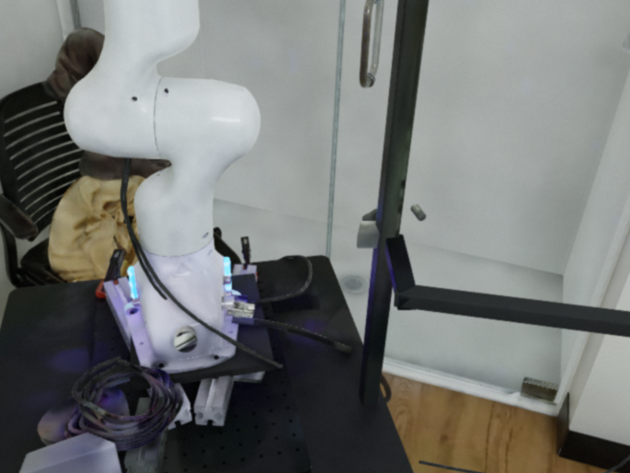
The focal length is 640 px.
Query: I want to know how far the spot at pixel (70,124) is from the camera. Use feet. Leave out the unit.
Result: 2.8
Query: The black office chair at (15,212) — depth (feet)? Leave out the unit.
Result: 4.7
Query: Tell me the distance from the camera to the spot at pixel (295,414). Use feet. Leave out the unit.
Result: 3.1
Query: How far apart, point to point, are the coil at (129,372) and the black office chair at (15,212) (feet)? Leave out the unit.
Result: 2.3
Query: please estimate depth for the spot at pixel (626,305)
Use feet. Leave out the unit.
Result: 4.9
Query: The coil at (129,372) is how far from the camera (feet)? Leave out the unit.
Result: 3.0
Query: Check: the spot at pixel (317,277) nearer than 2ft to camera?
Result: No
